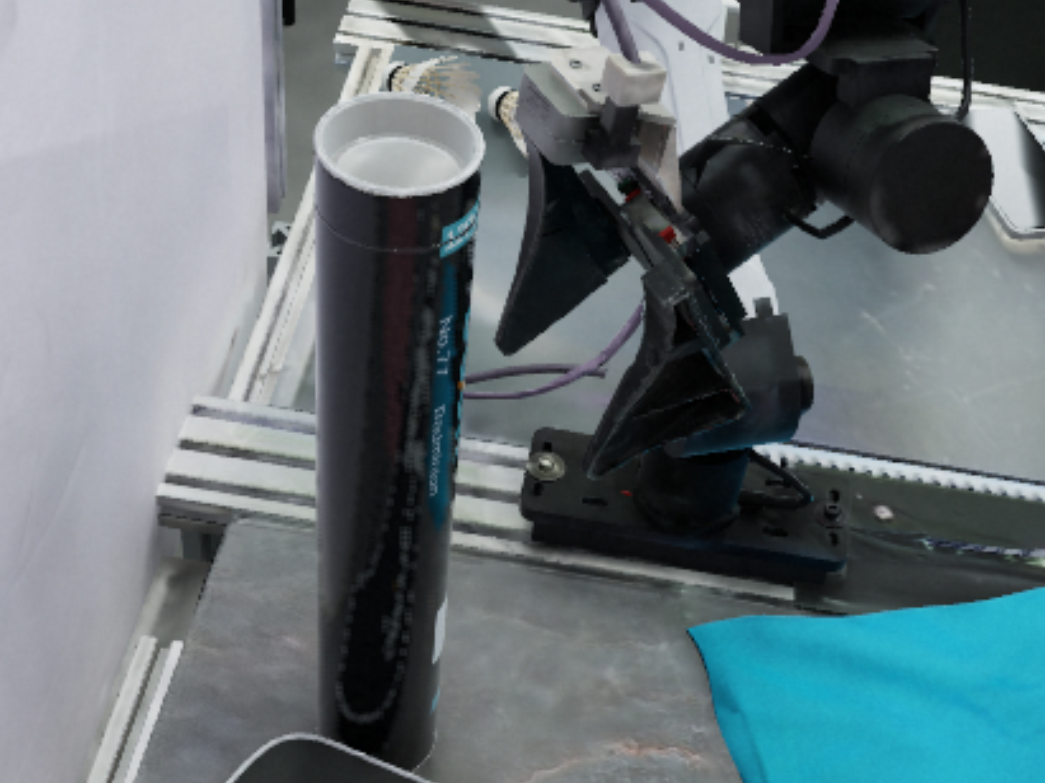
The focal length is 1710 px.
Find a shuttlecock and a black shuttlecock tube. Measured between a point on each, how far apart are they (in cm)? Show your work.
Shuttlecock: pixel (469, 92), depth ≈ 130.8 cm
Black shuttlecock tube: pixel (400, 410), depth ≈ 71.1 cm
Gap in the image plane ≈ 25.5 cm
Depth gap = 130.8 − 71.1 = 59.7 cm
Straight-line distance = √(gap in the image plane² + depth gap²) = √(25.5² + 59.7²) = 64.9 cm
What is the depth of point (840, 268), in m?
1.247
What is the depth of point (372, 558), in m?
0.777
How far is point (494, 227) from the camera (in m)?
1.240
